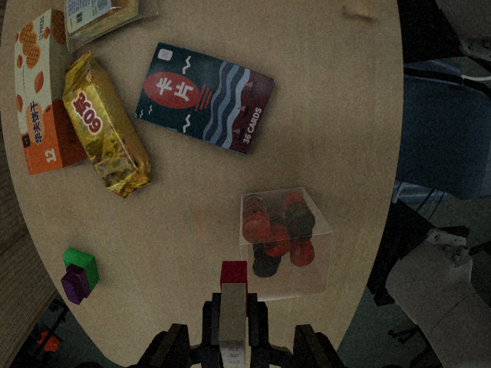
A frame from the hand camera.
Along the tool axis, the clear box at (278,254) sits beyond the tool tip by one hundred millimetres.
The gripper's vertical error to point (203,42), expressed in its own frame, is two hundred fifty-four millimetres up.
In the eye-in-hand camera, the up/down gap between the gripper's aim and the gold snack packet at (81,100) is one hundred eighty-four millimetres up.
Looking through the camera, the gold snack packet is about two hundred ten millimetres away.
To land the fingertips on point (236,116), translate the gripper eight millimetres to the left, one hundred sixty-one millimetres up and one hundred forty-nine millimetres forward.
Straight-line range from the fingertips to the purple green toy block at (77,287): three hundred forty-nine millimetres.
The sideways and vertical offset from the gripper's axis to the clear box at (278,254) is thirty-one millimetres to the right and twenty millimetres up.
